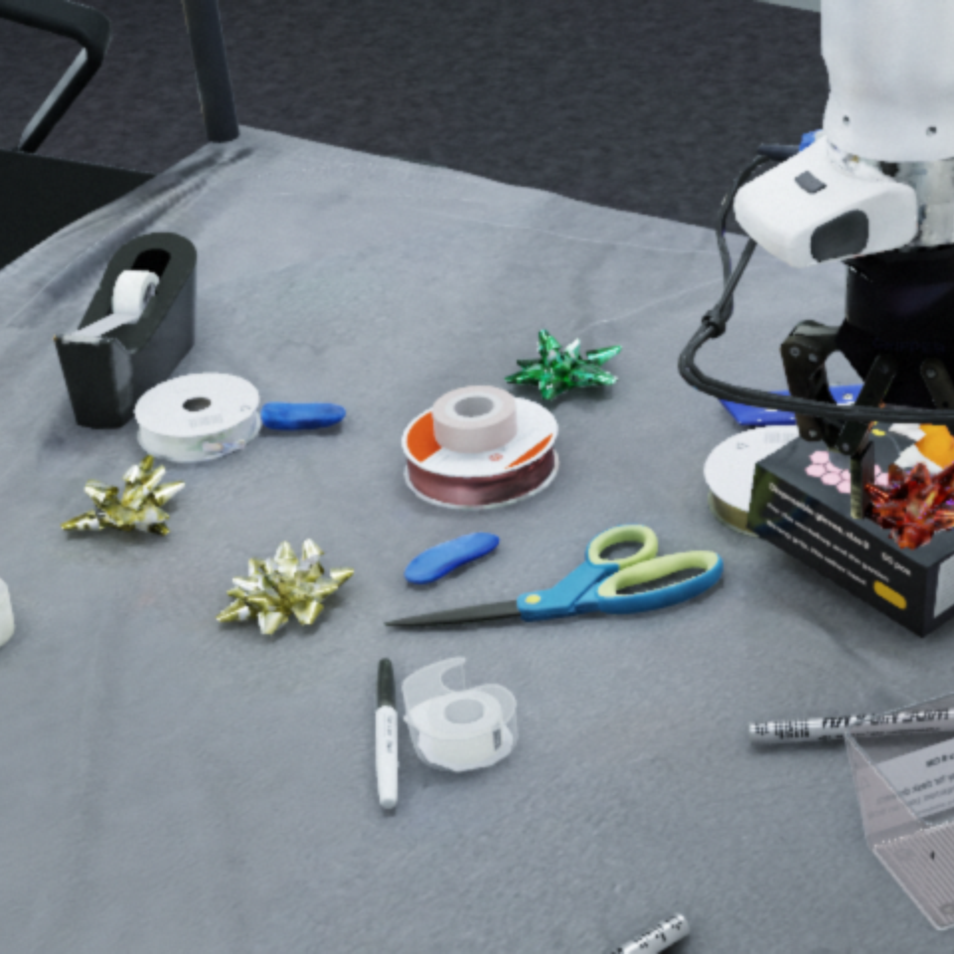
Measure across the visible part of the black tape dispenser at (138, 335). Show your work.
True size ≈ 7.3 cm
Edges: (91, 301), (178, 364)
Apparent size = sqrt((178 - 91)^2 + (364 - 301)^2) = 107 px
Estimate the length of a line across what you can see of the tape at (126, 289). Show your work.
True size ≈ 3.3 cm
Edges: (118, 313), (144, 272)
Apparent size = sqrt((144 - 118)^2 + (313 - 272)^2) = 49 px
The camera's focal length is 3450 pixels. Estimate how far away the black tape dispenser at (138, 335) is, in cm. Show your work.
Depth = focal length * true size / apparent size = 3450 * 7.3 / 107 = 235.4 cm
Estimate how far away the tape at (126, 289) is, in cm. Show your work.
Depth = focal length * true size / apparent size = 3450 * 3.3 / 49 = 232.3 cm
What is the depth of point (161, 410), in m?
2.266
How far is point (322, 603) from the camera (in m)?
2.090
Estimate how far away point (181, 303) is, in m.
2.340
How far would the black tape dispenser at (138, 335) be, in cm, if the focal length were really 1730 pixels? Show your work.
Depth = focal length * true size / apparent size = 1730 * 7.3 / 107 = 118.0 cm
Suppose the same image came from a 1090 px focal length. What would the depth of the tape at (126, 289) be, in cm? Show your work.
Depth = focal length * true size / apparent size = 1090 * 3.3 / 49 = 73.4 cm
